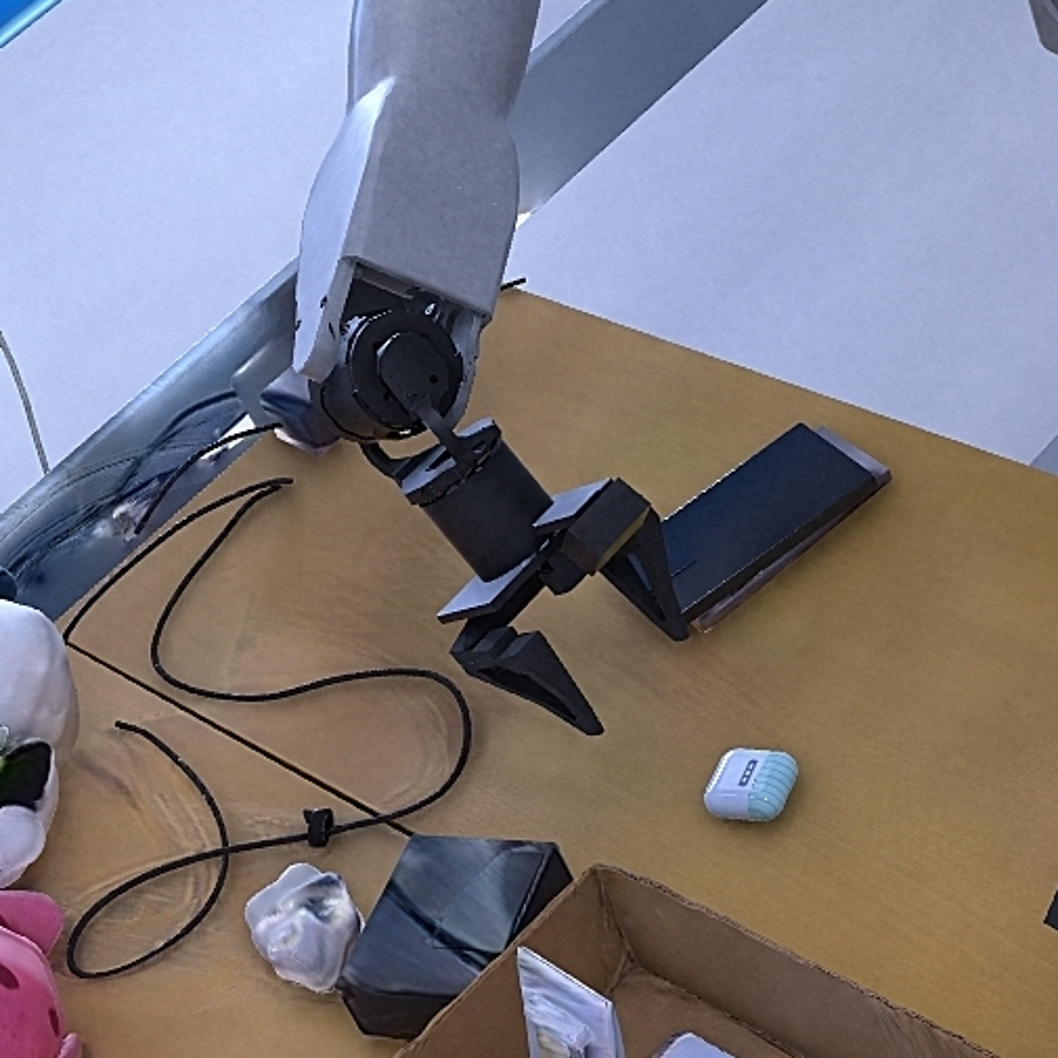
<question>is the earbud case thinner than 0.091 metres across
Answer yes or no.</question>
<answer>Yes</answer>
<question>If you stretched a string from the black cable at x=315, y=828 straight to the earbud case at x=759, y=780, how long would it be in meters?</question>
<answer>0.27</answer>
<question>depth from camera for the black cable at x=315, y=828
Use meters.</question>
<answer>1.69</answer>
